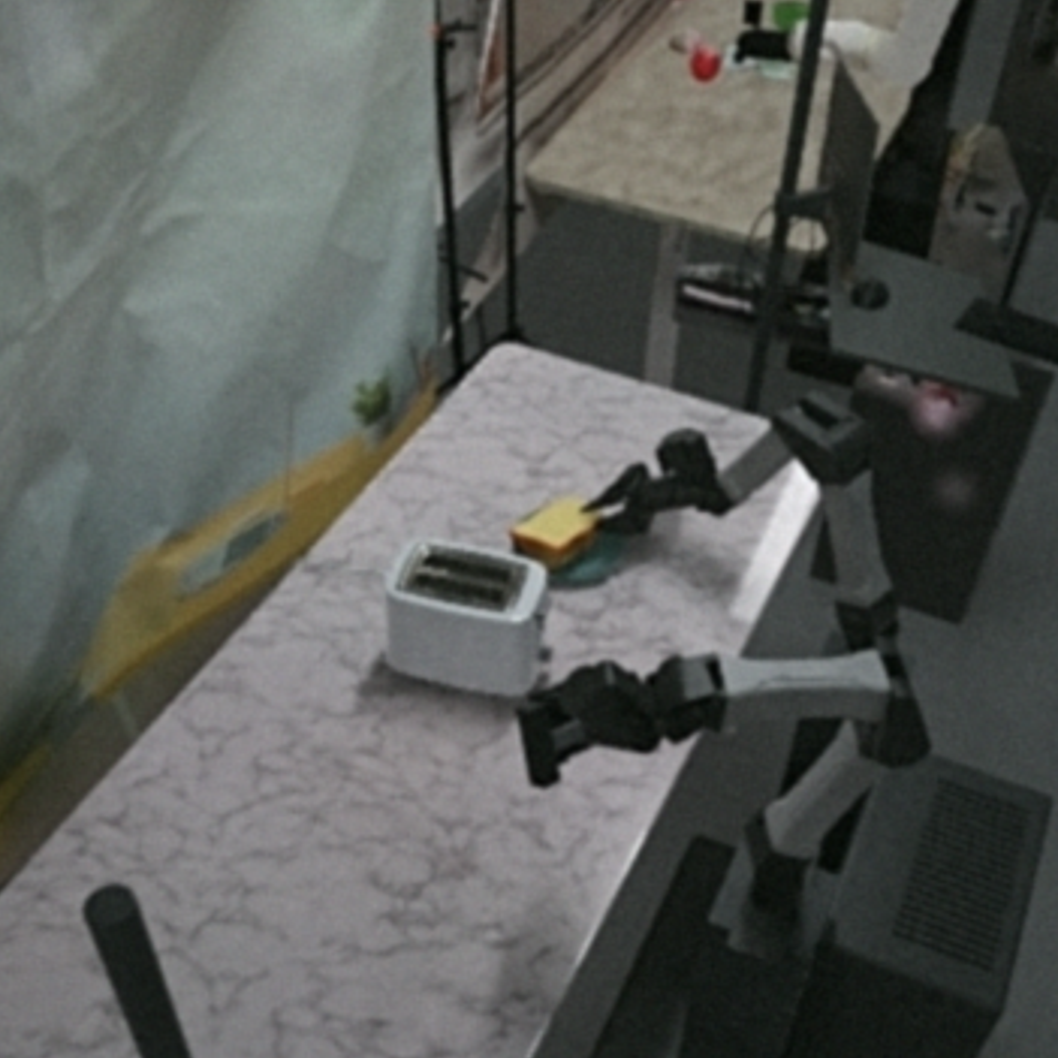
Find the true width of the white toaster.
24 centimeters
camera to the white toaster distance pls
185 centimeters
